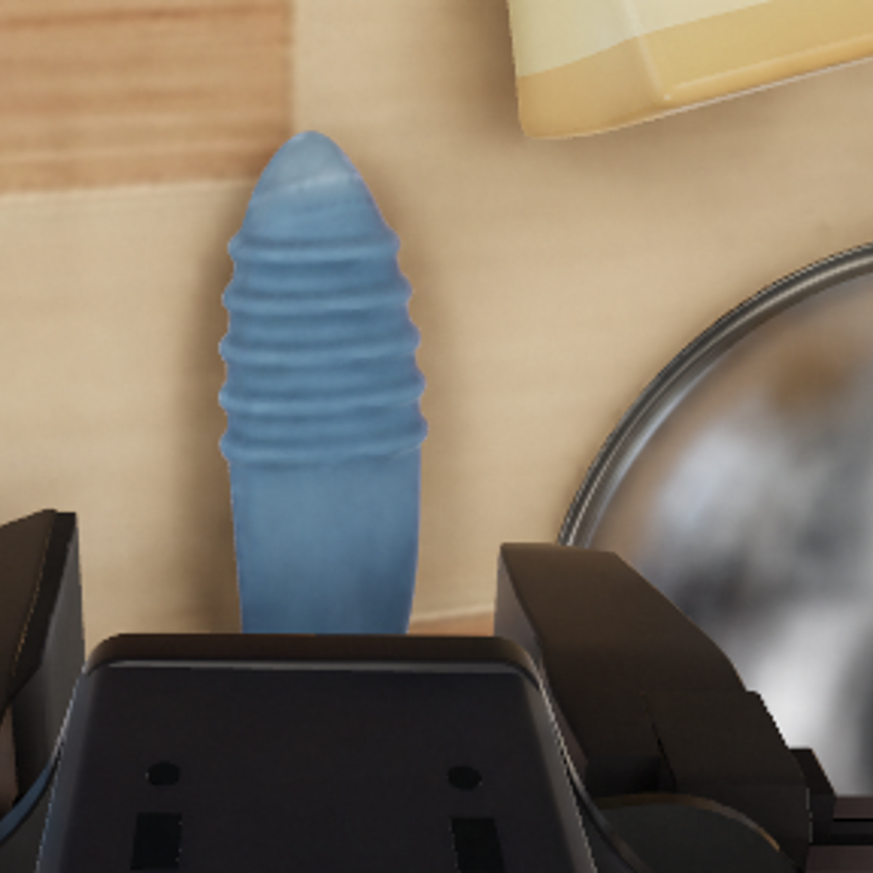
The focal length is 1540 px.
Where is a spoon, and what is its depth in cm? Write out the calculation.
Location: (292, 316)
Edge pixels: (225, 381), (426, 381)
Apparent span = 426 - 225 = 201 px
Real span ≈ 2.2 cm
Depth = focal length × real span / apparent span = 1540 × 2.2 / 201 = 16.9 cm
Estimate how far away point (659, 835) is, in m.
0.106
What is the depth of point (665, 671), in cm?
12.7
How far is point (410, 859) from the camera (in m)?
0.074
